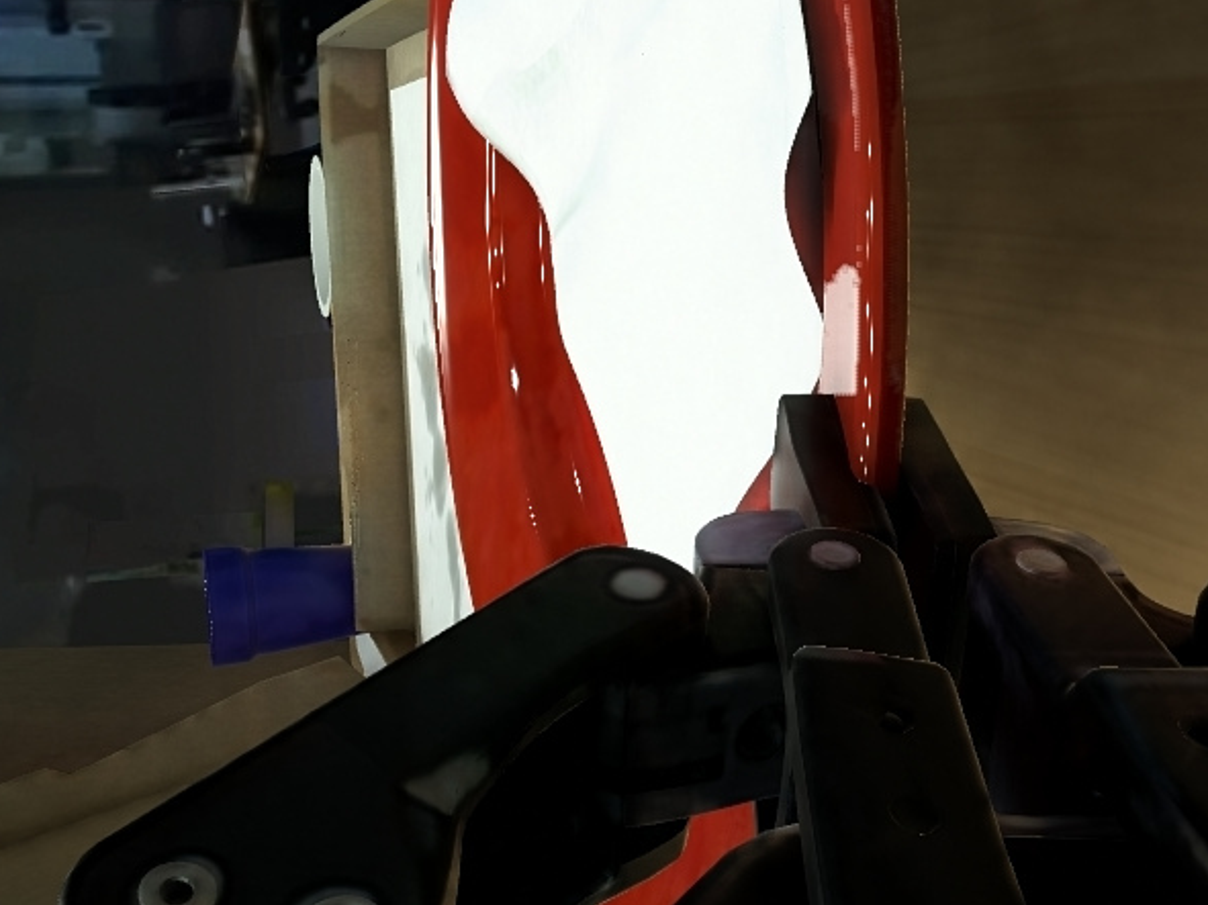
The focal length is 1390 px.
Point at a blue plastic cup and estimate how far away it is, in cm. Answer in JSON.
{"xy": [248, 599], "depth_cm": 101.8}
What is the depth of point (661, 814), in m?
0.12
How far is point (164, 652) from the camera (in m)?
1.46
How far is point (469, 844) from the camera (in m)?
0.12
